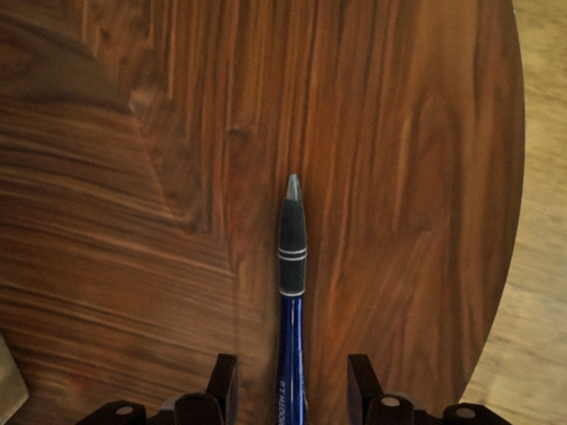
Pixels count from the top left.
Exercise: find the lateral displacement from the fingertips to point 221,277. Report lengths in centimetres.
Left 3.1 cm.
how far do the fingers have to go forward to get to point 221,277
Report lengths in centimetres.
5.7 cm.
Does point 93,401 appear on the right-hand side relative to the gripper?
Nope.
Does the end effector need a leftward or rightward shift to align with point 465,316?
Right.
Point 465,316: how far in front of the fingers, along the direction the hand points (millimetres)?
57 mm.
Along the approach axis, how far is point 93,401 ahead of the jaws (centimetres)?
5.7 cm.
